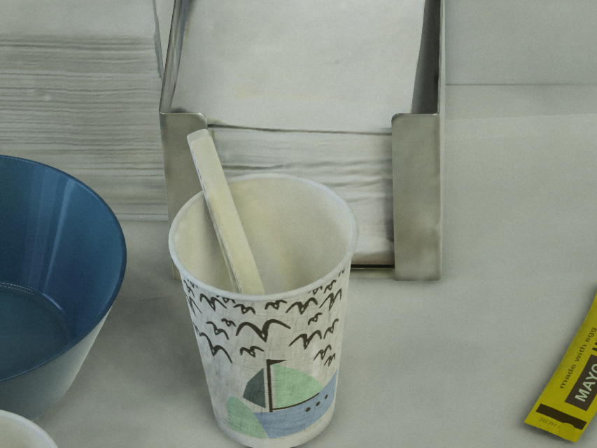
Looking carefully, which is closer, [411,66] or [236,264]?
[236,264]

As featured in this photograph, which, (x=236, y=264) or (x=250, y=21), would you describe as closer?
(x=236, y=264)

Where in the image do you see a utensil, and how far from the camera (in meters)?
(218, 181), 1.258 meters

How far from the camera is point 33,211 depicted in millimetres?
1366

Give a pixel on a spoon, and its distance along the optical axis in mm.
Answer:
(203, 133), 1257 mm

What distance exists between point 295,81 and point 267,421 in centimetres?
19.4

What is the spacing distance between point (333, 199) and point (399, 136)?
0.239ft

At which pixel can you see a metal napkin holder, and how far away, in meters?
(418, 264), 1.369 meters

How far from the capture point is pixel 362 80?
1.36m

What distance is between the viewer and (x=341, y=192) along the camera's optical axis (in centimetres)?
135.4

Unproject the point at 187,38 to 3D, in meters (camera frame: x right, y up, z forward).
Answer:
(-0.058, 0.097, 1.402)

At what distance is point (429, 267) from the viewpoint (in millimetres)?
1370

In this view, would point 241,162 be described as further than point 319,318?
Yes

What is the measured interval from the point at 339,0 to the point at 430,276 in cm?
15.5

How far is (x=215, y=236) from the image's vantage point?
1.28 metres

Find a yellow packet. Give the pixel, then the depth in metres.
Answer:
(580, 371), 1.311 metres

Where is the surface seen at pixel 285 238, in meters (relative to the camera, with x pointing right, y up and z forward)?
(-0.006, -0.007, 1.289)

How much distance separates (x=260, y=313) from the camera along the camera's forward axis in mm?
1215

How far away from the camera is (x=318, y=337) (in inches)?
48.90

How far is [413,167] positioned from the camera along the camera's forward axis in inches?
52.26

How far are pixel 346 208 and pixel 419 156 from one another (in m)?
0.09
